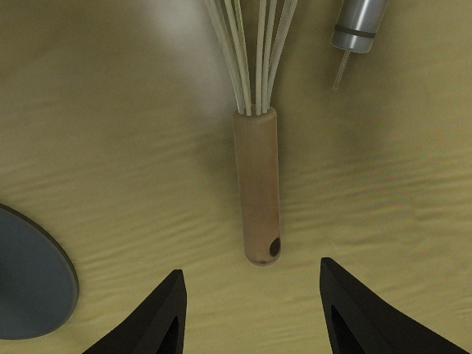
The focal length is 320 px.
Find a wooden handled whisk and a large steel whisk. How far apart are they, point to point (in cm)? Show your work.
Wooden handled whisk: at (251, 168), depth ≈ 16.5 cm
Large steel whisk: at (362, 20), depth ≈ 14.0 cm
Offset across the image ≈ 7.9 cm
Depth offset = 16.5 - 14.0 = 2.5 cm
Straight-line distance = √(offset across the image² + depth offset²) = √(7.9² + 2.5²) = 8.3 cm
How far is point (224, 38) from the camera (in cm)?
13.3
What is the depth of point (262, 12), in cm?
12.4
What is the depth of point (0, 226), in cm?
21.6
